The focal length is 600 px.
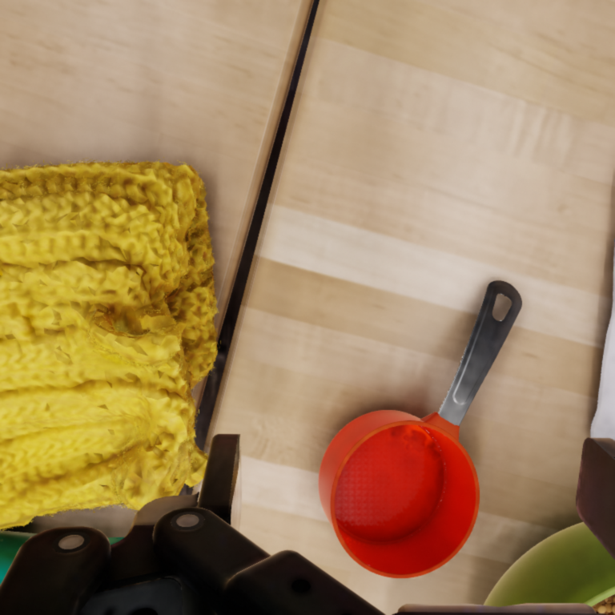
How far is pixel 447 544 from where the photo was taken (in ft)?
0.954

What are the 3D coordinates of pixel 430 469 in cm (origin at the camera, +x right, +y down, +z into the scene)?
(6.5, 8.5, 31.6)

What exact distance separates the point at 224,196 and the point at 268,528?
17.9cm

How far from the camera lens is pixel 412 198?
0.959 feet

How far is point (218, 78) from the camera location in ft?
0.909

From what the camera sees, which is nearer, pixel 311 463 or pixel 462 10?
pixel 462 10

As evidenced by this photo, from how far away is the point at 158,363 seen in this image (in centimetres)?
23.3

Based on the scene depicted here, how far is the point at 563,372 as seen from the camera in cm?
31.5

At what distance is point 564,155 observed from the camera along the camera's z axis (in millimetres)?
291

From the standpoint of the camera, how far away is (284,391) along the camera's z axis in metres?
0.311

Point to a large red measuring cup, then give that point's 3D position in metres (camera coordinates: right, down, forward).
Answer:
[387, 526], at (0.042, 0.114, 0.311)

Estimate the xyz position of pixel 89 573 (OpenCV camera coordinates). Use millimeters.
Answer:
(-34, 41, 92)

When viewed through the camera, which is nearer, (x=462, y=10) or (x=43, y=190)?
(x=43, y=190)

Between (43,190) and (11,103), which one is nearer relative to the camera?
(43,190)

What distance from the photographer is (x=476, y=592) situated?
1.120ft

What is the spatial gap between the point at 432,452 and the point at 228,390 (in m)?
0.112

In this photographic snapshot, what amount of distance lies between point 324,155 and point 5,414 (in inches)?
7.42

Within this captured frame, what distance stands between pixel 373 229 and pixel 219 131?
0.286 feet
